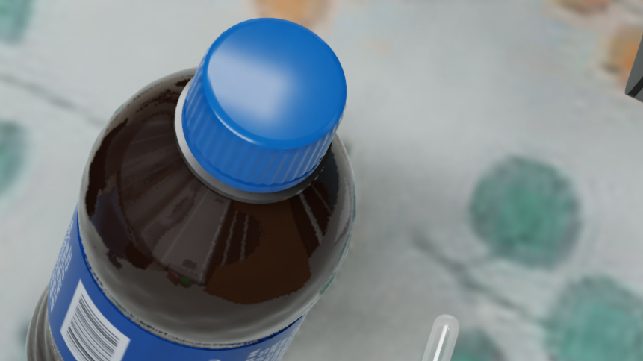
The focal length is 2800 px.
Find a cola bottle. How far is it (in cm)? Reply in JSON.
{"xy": [173, 256], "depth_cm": 56.5}
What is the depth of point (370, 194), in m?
0.721
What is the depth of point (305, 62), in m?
0.543
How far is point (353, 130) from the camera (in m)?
0.727
